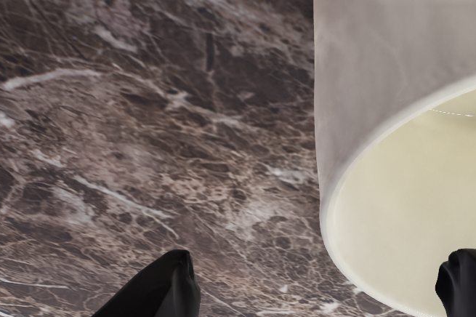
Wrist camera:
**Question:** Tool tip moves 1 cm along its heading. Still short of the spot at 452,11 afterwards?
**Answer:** yes

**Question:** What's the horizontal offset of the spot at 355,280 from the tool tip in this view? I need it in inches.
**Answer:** Approximately 0.4 in to the right.

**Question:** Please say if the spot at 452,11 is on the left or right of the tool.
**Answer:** Pretty sure it's right.

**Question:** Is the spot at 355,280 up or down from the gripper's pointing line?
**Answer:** You'd move down.

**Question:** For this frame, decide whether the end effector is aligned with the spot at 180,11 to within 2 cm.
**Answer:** no

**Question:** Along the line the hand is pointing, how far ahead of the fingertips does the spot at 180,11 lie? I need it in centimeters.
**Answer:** Looks like 11.7 cm.

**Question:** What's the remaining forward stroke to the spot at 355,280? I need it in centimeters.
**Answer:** 3.4 cm more.

